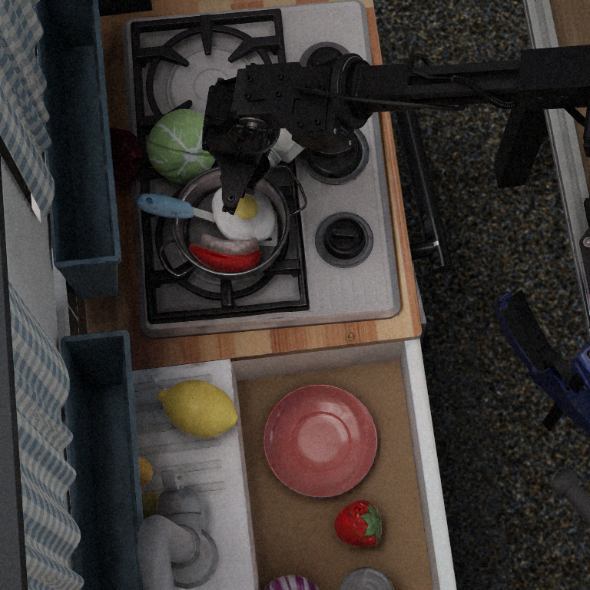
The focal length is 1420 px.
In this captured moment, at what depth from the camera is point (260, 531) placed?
1237 mm

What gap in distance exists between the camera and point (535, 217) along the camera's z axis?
177.7 cm

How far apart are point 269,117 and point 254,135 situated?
0.023 metres

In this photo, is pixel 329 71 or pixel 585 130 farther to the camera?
pixel 329 71

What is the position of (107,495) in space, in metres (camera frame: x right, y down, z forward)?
(-0.146, 0.156, 1.106)

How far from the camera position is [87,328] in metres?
1.198

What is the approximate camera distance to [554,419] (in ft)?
4.330

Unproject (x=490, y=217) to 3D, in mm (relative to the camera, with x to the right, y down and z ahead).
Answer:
(244, -97, 1779)

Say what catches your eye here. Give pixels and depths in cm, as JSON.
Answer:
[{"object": "black stove knob", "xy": [351, 241], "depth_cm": 118.7}, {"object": "red plate", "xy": [322, 437], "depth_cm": 124.7}, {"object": "oven door", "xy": [426, 198], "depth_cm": 128.2}, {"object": "light blue utensil handle", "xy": [162, 209], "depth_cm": 114.0}, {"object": "lemon", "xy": [196, 399], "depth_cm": 113.2}, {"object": "tap spout", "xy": [156, 542], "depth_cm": 93.0}]

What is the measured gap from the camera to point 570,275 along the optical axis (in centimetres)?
175.4

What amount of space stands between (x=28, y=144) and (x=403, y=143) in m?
0.478

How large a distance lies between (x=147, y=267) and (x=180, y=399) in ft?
0.407

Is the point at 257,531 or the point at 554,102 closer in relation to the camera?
the point at 554,102

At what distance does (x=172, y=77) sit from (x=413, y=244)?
0.851 feet

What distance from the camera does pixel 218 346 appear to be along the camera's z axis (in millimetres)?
1191

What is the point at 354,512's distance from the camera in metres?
1.195

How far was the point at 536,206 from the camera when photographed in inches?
70.13

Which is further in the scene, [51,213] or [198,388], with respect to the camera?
[198,388]
